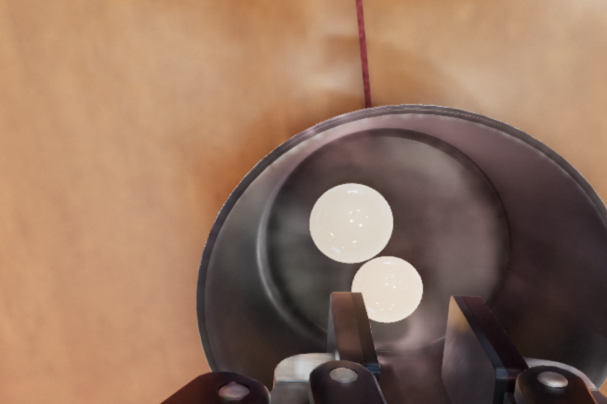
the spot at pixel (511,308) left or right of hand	right
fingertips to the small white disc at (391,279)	18 mm
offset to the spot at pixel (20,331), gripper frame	left: 97 mm, then down: 12 mm, then forward: 27 mm
